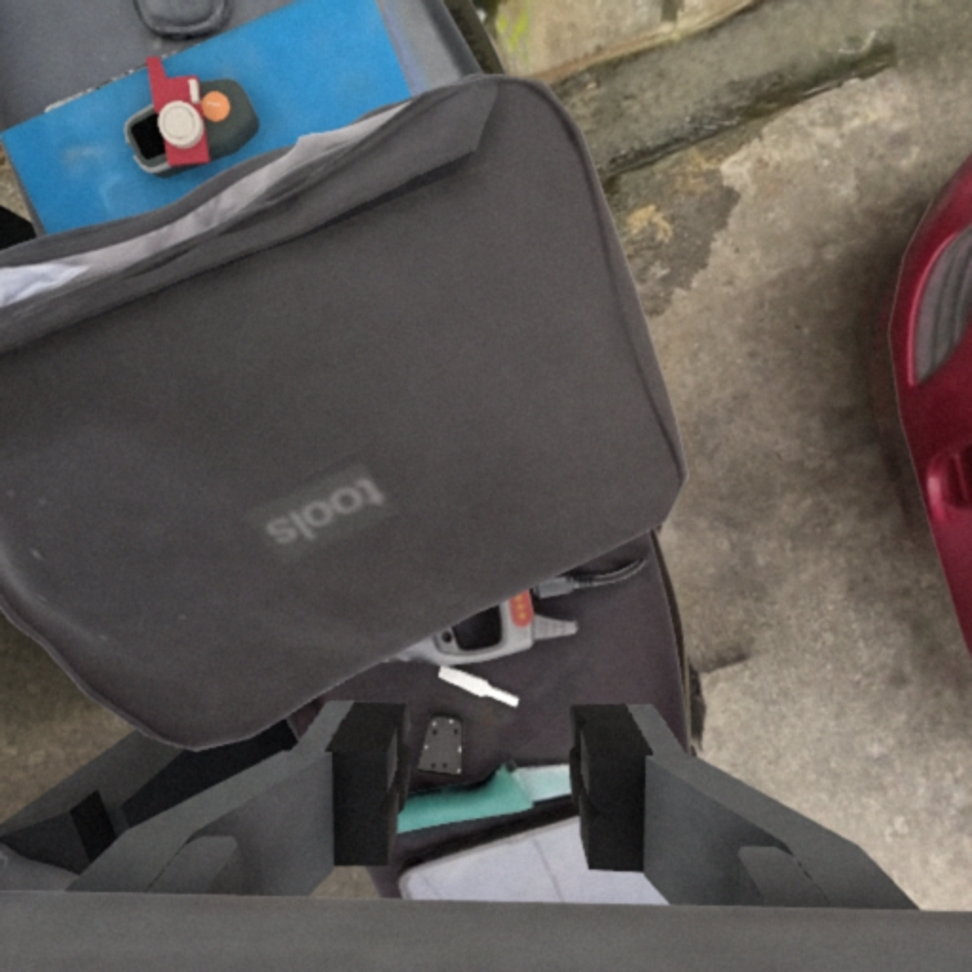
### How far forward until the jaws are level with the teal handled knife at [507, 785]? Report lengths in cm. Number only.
17.7

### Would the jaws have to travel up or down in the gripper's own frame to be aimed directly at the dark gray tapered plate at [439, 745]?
down

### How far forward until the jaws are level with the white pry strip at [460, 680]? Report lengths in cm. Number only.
18.7

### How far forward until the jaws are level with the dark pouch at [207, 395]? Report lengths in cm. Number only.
3.1

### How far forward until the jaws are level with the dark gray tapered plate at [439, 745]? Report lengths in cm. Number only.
18.6

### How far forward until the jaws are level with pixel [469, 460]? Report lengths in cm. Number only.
5.0

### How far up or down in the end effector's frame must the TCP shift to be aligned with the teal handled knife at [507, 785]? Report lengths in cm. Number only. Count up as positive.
-13.8

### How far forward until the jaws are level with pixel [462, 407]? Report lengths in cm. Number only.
4.6

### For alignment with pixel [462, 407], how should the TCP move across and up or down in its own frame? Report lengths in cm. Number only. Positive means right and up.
[-0.9, 6.9]

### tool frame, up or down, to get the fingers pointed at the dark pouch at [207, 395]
up

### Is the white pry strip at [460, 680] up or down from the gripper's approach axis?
down

